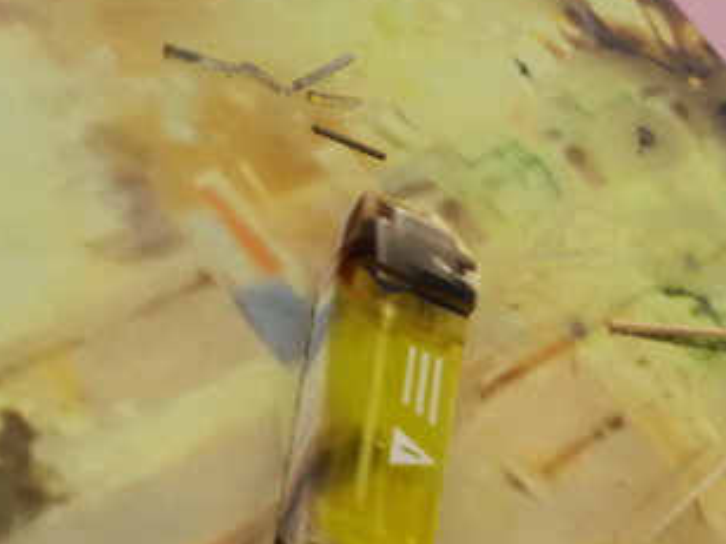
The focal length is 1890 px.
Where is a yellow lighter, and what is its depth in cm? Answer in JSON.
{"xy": [406, 335], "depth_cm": 34.5}
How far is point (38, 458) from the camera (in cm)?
29.5
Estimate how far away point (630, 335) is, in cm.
39.5
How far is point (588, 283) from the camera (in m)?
0.397
